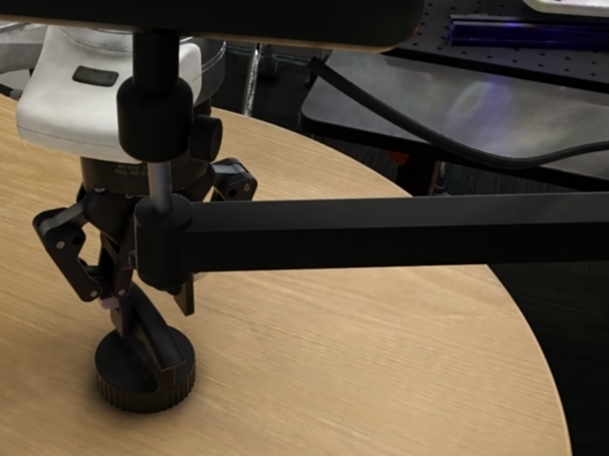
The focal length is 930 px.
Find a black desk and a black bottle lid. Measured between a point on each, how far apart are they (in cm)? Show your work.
Black desk: at (406, 93), depth ≈ 91.3 cm
Black bottle lid: at (142, 388), depth ≈ 60.2 cm
Difference across the image ≈ 34.8 cm
Depth difference = 91.3 - 60.2 = 31.1 cm
Total distance = √(difference across the image² + depth difference²) = √(34.8² + 31.1²) = 46.7 cm
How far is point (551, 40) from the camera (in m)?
0.959
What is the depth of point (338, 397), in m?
0.624
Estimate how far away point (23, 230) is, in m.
0.760
